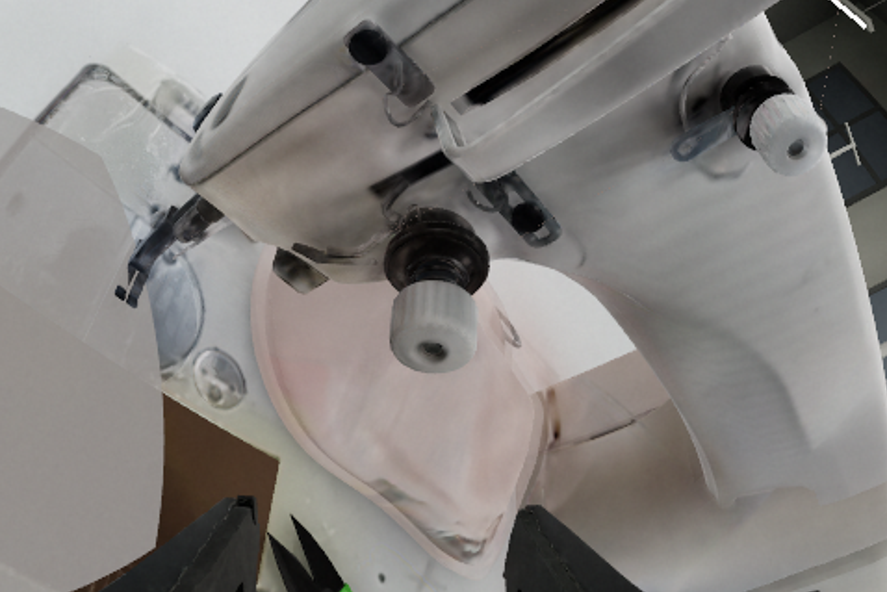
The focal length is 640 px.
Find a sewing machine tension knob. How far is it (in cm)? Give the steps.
Location: (453, 320)
Edge pixels: (434, 280), (434, 373)
Apparent size = 373 - 280 = 93 px
True size ≈ 2.0 cm
Depth = focal length * true size / apparent size = 640 * 2.0 / 93 = 13.8 cm
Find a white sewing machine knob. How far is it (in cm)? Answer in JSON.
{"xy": [772, 145], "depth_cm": 10.0}
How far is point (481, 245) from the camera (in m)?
0.147
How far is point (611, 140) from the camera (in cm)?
12.8
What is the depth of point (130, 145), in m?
0.256
